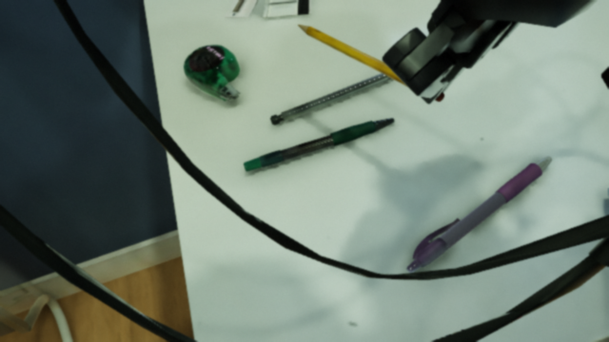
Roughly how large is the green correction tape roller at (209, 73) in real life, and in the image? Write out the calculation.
True size ~ 5.2 cm
Edge pixels: (185, 74), (239, 72)
Size in the image = sqrt((239 - 185)**2 + (74 - 72)**2) = 54 px
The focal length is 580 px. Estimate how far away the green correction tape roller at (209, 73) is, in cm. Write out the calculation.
Depth = focal length * true size / size in the image = 580 * 5.2 / 54 = 55.9 cm
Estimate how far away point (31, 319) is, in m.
1.161
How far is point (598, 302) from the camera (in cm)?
36.3
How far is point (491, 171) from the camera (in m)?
0.444
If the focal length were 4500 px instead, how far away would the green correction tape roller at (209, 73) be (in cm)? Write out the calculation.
Depth = focal length * true size / size in the image = 4500 * 5.2 / 54 = 433.3 cm
